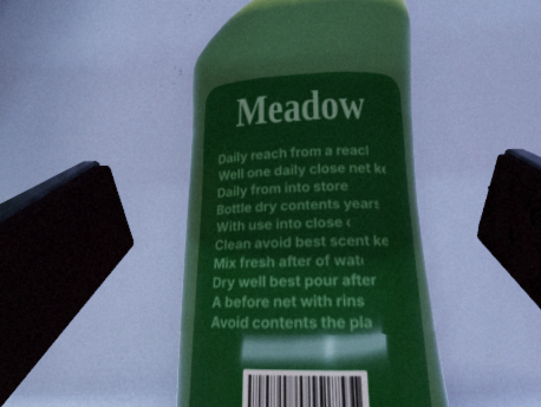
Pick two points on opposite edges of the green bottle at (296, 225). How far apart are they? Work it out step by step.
True span ≈ 7.3 cm
Opposite edges: (185, 225), (420, 225)
Span in pixels = 420 - 185 = 235 px
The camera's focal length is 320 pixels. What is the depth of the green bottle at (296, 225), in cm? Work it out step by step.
Depth = focal length * true span / span in pixels = 320 * 7.3 / 235 = 9.9 cm
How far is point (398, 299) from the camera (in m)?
0.088
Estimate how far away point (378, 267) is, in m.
0.089
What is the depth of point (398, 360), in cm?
8.3
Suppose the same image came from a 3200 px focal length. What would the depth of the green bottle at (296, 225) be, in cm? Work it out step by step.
Depth = focal length * true span / span in pixels = 3200 * 7.3 / 235 = 99.4 cm
